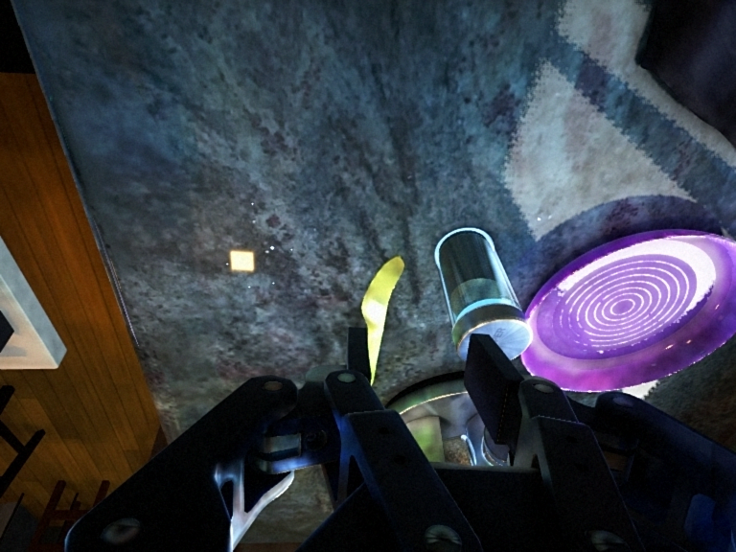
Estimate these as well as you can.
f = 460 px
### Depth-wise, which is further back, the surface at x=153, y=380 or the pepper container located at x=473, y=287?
surface at x=153, y=380

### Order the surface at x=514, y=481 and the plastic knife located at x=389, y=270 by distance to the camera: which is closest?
surface at x=514, y=481

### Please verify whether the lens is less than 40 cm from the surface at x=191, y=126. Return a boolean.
True

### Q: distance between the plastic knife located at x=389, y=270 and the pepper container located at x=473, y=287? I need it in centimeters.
8.5

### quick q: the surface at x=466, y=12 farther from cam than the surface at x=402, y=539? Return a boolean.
True

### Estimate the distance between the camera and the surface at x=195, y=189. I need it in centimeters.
29.6

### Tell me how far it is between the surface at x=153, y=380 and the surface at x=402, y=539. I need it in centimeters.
42.2

